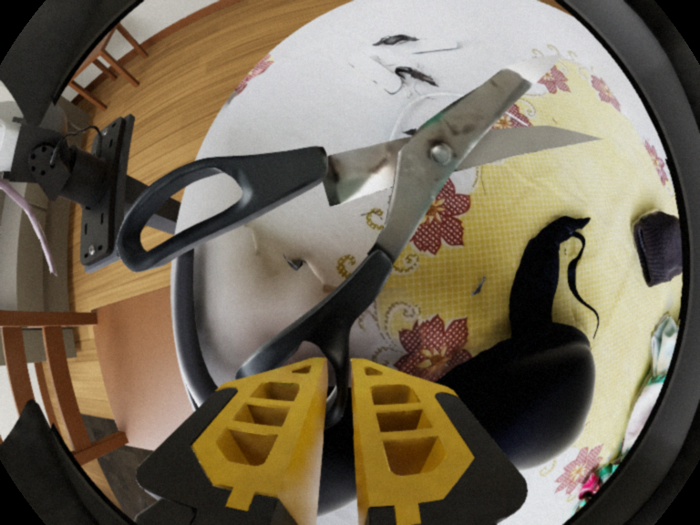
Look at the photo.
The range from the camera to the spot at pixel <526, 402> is 0.127 m.
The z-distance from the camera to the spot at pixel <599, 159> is 0.206 m.
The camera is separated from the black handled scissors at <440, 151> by 0.079 m.
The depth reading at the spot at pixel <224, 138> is 0.243 m.
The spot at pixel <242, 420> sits 0.053 m from the camera.
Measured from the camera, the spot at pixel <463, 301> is 0.204 m away.
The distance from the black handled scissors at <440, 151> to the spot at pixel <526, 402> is 0.148 m.
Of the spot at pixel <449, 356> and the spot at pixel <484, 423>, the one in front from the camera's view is the spot at pixel <484, 423>.
